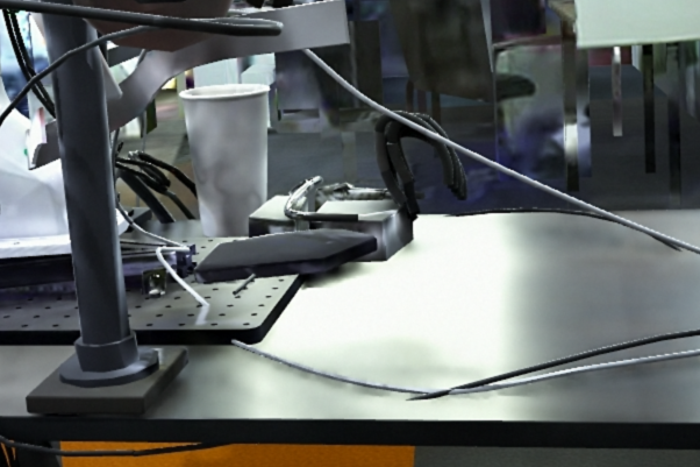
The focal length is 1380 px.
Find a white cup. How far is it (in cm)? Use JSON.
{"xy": [235, 147], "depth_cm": 135.8}
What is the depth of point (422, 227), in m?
1.381
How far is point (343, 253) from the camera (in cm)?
119.9
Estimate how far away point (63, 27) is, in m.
0.889
